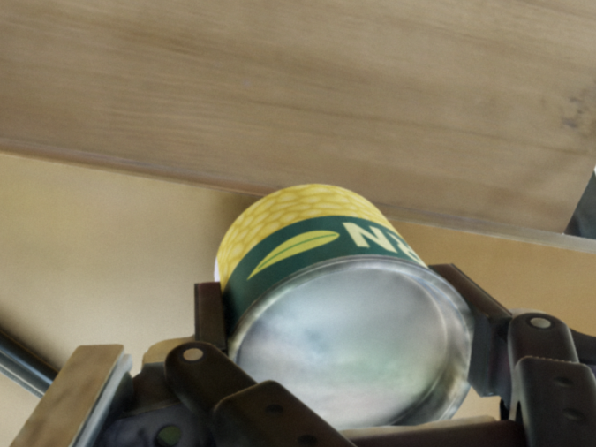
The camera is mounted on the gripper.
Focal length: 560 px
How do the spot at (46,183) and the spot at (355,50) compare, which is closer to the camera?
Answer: the spot at (46,183)
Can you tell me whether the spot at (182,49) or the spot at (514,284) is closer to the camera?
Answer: the spot at (514,284)
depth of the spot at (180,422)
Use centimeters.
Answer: 11.1 centimetres
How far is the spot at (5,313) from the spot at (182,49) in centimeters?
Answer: 16.5 centimetres
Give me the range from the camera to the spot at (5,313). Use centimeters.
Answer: 20.3 centimetres
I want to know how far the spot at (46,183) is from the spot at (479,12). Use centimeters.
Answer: 25.1 centimetres
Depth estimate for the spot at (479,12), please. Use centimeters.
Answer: 31.9 centimetres
